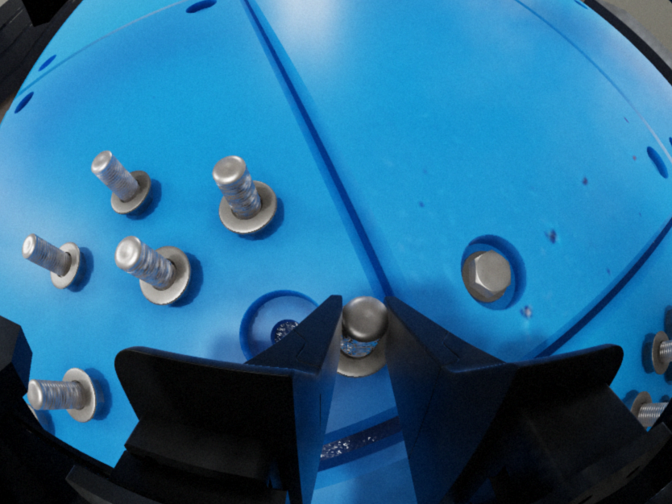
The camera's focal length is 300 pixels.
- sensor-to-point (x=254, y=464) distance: 34 millimeters
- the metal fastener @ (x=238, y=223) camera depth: 151 millimeters
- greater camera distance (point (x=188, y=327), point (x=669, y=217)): point (x=669, y=217)
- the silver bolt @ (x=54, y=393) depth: 92 millimeters
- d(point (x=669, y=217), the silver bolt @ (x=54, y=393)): 511 millimeters
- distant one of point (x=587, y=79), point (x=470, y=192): point (x=587, y=79)
